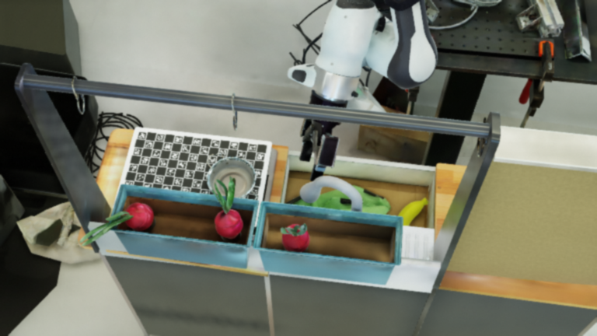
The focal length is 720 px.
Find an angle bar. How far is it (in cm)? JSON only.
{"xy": [574, 26], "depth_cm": 155.0}
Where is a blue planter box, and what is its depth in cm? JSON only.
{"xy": [368, 259], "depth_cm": 133.8}
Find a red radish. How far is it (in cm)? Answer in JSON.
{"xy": [140, 213], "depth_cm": 132.0}
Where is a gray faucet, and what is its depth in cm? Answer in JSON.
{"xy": [311, 193], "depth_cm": 135.2}
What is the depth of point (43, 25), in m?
2.247
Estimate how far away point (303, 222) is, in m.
1.351
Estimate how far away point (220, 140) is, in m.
1.547
